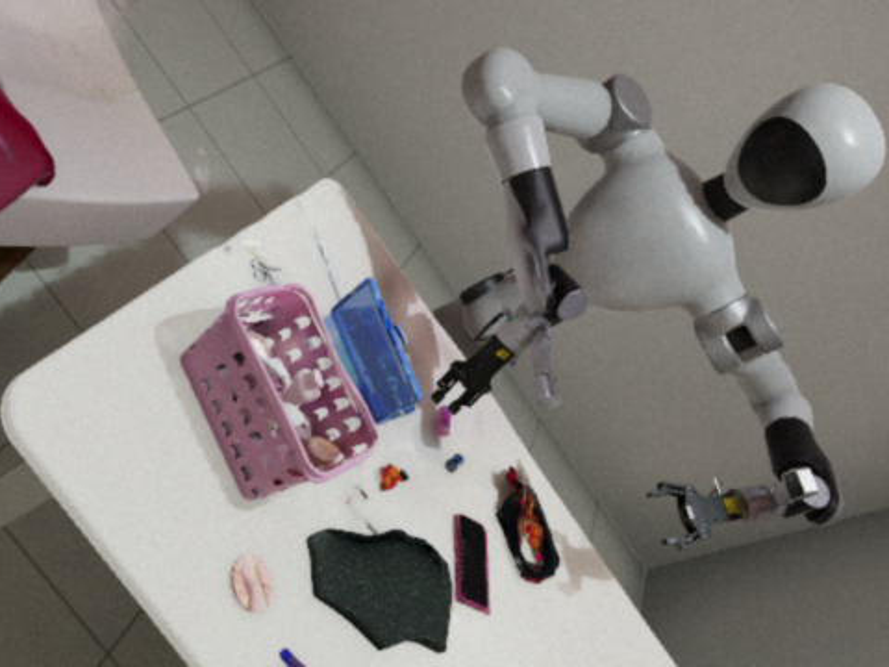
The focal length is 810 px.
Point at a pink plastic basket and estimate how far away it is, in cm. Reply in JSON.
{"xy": [286, 312], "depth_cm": 112.9}
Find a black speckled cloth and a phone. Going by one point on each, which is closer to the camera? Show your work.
Black speckled cloth: pixel (391, 603), depth ≈ 111.4 cm
Phone: pixel (471, 584), depth ≈ 129.3 cm
Depths: 111.4 < 129.3
Closer to the camera: black speckled cloth
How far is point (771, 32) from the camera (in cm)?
251.9
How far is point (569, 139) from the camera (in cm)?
291.7
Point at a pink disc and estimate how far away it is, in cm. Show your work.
Pixel: (245, 567)
Opposite edges: (252, 554), (252, 613)
Size in the image = 613 − 554 = 59 px
True size ≈ 7.1 cm
Distance from the camera = focal length × true size ÷ size in the image = 810 × 7.1 ÷ 59 = 97.5 cm
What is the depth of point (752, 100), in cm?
262.0
